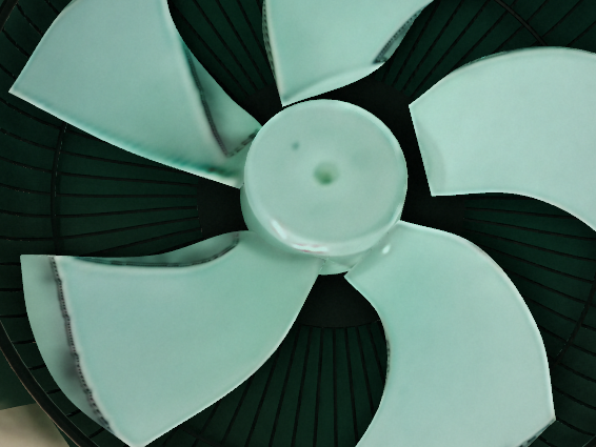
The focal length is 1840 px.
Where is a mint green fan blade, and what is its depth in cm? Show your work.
Location: (104, 327)
Edges: (128, 445), (382, 120)
Size in pixels = sqrt((382 - 128)^2 + (445 - 120)^2) = 412 px
Physical size ≈ 16.1 cm
Distance = focal length * physical size / size in pixels = 1840 * 16.1 / 412 = 71.9 cm
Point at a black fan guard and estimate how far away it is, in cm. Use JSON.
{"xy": [258, 102], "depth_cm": 76.1}
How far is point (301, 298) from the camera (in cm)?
70.1
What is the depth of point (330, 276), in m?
0.74
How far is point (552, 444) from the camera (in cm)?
71.3
